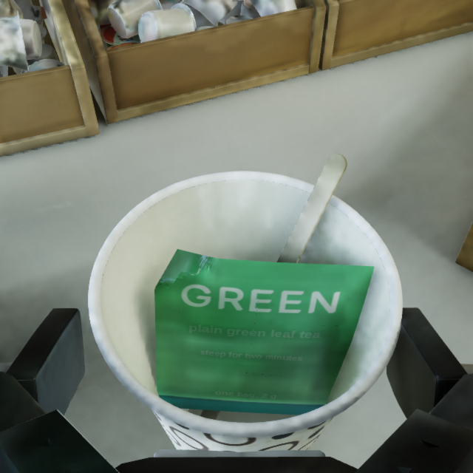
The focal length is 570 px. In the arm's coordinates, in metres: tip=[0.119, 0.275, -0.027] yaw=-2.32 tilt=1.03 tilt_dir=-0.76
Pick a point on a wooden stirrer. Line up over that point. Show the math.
Wooden stirrer: pixel (312, 219)
Going straight down, the gripper lands at: (237, 351)
Gap right in the picture ~ 0.024 m
Gap up in the picture ~ 0.026 m
Picture right, in the arm's axes = (cos(yaw), sin(yaw)) = (cos(-2.32), sin(-2.32)) = (-0.681, -0.732)
Picture up, in the arm's axes = (-sin(yaw), cos(yaw)) = (0.732, -0.681)
Move = gap right * picture right + gap up * picture up = 0.024 * (-0.681, -0.732) + 0.026 * (0.732, -0.681) = (0.003, -0.035) m
New position = tip + move = (0.119, 0.275) + (0.003, -0.035) = (0.122, 0.240) m
Distance to move = sqrt(0.003**2 + (-0.035)**2) = 0.035 m
Lined up to begin with (within 0.02 m)? 0.035 >= 0.02, so no
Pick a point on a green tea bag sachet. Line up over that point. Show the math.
Green tea bag sachet: pixel (282, 351)
Going straight down, the gripper lands at: (237, 351)
Gap right in the picture ~ 0.014 m
Gap up in the picture ~ -0.001 m
Picture right, in the arm's axes = (cos(yaw), sin(yaw)) = (cos(-2.32), sin(-2.32)) = (-0.681, -0.732)
Picture up, in the arm's axes = (-sin(yaw), cos(yaw)) = (0.732, -0.681)
Move = gap right * picture right + gap up * picture up = 0.014 * (-0.681, -0.732) + (-0.001) * (0.732, -0.681) = (-0.010, -0.010) m
New position = tip + move = (0.119, 0.275) + (-0.010, -0.010) = (0.109, 0.265) m
Distance to move = sqrt((-0.010)**2 + (-0.010)**2) = 0.014 m
Lined up to begin with (within 0.02 m)? 0.014 < 0.02, so yes
